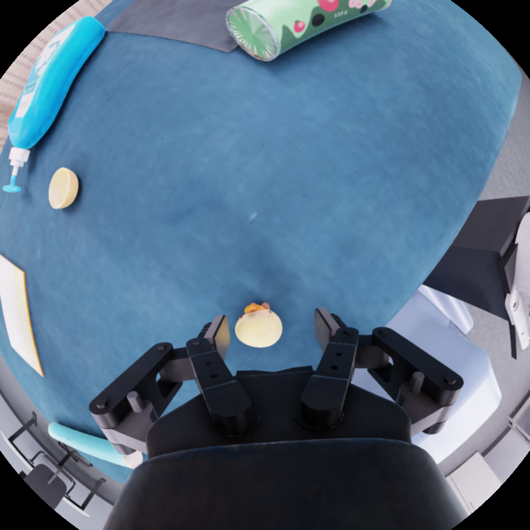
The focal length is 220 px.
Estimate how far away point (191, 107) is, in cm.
16.6
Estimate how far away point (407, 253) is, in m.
0.174
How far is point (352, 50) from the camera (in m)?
0.145
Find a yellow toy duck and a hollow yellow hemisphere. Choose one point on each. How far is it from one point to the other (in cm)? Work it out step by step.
Yellow toy duck: pixel (256, 322), depth ≈ 15.5 cm
Hollow yellow hemisphere: pixel (58, 183), depth ≈ 17.3 cm
Difference in the image plane ≈ 27.9 cm
Depth difference = 17.3 - 15.5 = 1.8 cm
Distance = sqrt(difference in the image plane^2 + depth difference^2) = sqrt(27.9^2 + 1.8^2) = 28.0 cm
